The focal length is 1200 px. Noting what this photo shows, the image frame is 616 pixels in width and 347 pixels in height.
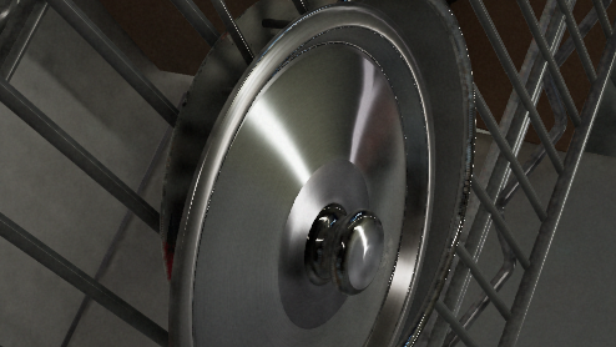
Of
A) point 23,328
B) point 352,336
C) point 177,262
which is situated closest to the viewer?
point 177,262

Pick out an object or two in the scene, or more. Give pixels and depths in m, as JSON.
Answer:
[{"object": "silver lid", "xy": [281, 192], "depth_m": 0.227}]

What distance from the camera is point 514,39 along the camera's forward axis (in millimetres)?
1223

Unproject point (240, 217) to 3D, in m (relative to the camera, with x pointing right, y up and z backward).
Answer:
(-0.012, -0.008, -0.219)

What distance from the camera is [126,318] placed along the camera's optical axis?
24.9 centimetres

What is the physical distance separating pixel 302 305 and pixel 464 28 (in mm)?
1031

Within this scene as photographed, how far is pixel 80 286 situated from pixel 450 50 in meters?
0.112

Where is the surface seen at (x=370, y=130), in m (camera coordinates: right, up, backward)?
(0.013, 0.009, -0.255)

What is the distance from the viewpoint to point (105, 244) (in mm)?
1354

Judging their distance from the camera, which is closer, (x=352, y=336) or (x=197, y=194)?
(x=197, y=194)

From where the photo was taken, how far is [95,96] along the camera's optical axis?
50.81 inches

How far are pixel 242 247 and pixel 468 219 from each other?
0.811 feet

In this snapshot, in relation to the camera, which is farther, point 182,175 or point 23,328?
point 23,328

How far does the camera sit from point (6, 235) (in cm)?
21.5

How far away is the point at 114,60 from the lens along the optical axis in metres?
0.230

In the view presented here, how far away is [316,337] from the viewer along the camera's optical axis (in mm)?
249

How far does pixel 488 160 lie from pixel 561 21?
0.064 m

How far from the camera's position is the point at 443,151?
31.1cm
